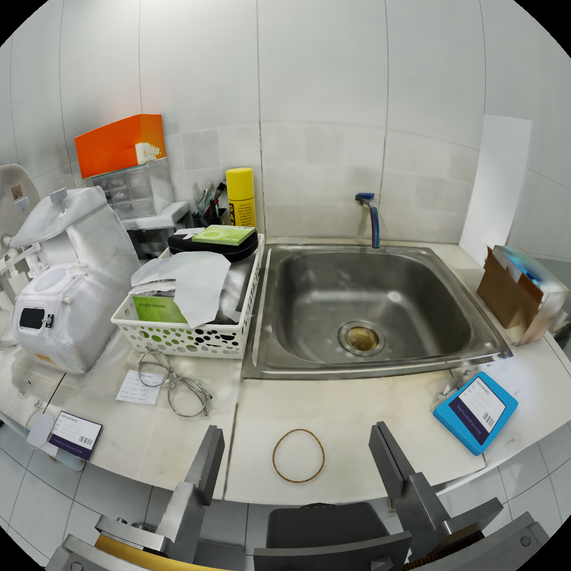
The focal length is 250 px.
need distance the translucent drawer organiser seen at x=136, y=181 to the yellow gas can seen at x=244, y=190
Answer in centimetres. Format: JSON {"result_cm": 26.2}
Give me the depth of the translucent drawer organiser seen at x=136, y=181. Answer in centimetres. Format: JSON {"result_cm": 48.8}
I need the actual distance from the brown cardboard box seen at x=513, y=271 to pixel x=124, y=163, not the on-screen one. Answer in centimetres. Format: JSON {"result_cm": 84.1}
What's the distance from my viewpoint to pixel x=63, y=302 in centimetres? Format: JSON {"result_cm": 26.3}
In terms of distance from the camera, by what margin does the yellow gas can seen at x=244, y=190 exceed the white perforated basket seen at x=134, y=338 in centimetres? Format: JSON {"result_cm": 20.5}
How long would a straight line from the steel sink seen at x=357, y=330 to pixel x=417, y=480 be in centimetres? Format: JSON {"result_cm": 55.8}
